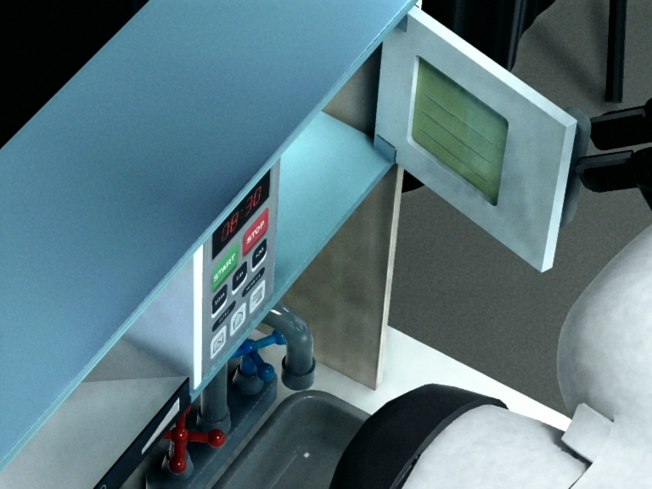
Between the spot at pixel <362, 480> and the spot at pixel <204, 41>, the one that lies farther from the camera is the spot at pixel <204, 41>.
Weighing the spot at pixel <401, 222> against the spot at pixel <383, 483> for camera distance, the nearer is the spot at pixel <383, 483>.
The z-distance from the camera to the spot at pixel <82, 419> is 1.32m.
